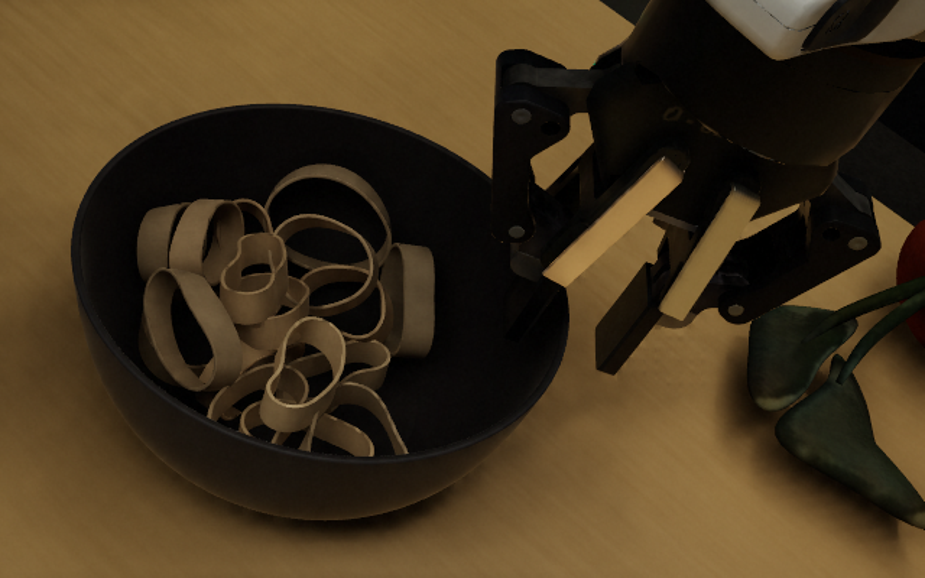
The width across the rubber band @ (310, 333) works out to 0.023 meters.
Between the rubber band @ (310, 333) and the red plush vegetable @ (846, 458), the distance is 0.209 meters.
